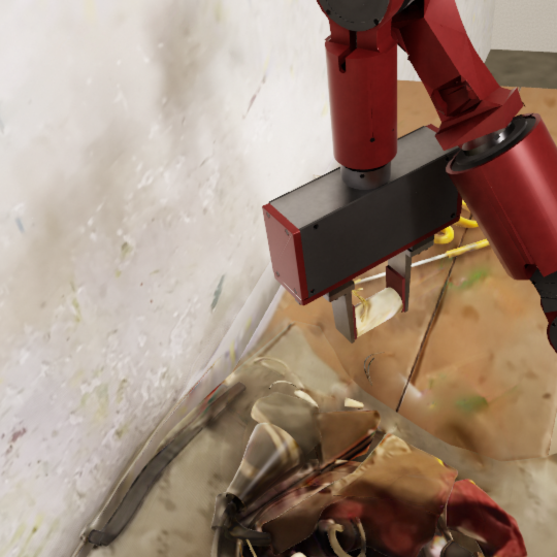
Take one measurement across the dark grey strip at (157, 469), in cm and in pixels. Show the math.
Real size ≈ 21.9 cm
Edge pixels: (93, 544), (228, 388)
Apparent size = √((228 − 93)² + (544 − 388)²) = 206 px
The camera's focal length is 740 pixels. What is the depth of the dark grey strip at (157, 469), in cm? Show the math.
Distance = focal length × real size ÷ apparent size = 740 × 21.9 ÷ 206 = 78.7 cm
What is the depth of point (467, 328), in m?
0.87
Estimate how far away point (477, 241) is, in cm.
96.9
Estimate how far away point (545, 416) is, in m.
0.77
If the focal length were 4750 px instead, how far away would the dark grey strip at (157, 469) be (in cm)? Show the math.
Distance = focal length × real size ÷ apparent size = 4750 × 21.9 ÷ 206 = 505.0 cm
